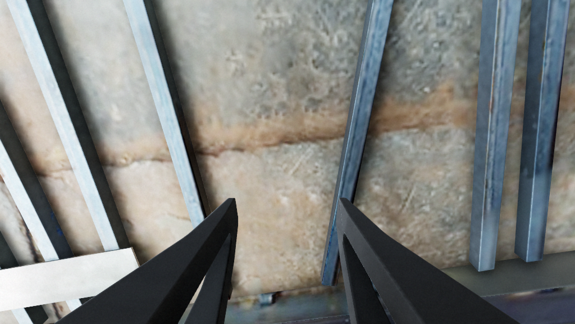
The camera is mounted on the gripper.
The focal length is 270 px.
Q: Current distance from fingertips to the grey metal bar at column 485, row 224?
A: about 13.8 centimeters
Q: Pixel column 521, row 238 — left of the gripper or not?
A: no
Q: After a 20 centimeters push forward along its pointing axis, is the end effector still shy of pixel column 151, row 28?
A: no
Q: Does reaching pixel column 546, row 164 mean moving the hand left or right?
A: right
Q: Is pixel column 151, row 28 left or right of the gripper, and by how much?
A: 7.2 centimeters left
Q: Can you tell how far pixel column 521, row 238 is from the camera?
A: about 18.4 centimeters
